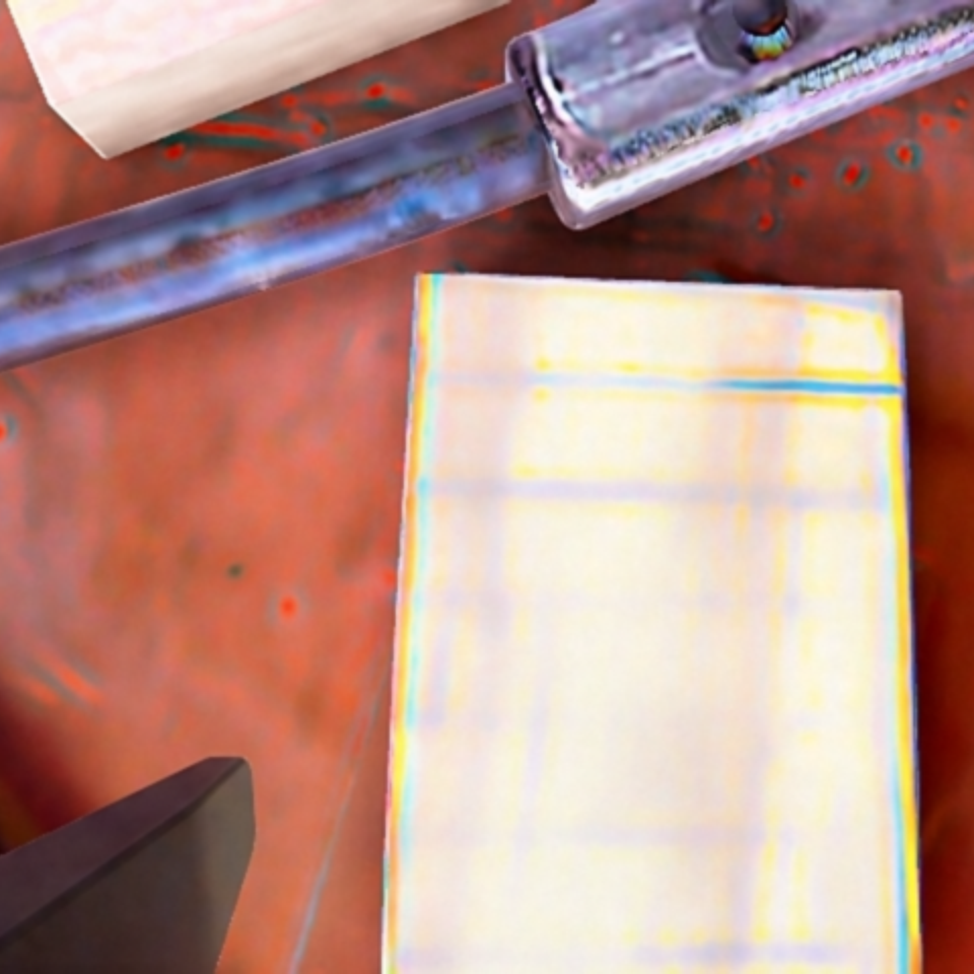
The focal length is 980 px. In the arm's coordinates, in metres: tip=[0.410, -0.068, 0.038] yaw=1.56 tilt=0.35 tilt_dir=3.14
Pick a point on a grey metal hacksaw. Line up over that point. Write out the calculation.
Grey metal hacksaw: at (751, 65)
Where the gripper would land: (637, 758)
Offset right in the image ≈ 0.017 m
Offset up in the image ≈ 0.098 m
Image right, in the arm's axes = (cos(yaw), sin(yaw)) = (cos(1.56), sin(1.56)) = (0.011, 1.000)
Image up, in the arm's axes = (-sin(yaw), cos(yaw)) = (-1.000, 0.011)
Move = offset right × image right + offset up × image up = 0.017 × (0.011, 1.000) + 0.098 × (-1.000, 0.011) = (-0.098, 0.018) m
New position = tip + move = (0.410, -0.068) + (-0.098, 0.018) = (0.312, -0.050) m
Length of the move = √((-0.098)² + 0.018²) = 0.100 m
Already lined up (within 0.02 m)? 0.100 ≥ 0.02, so no
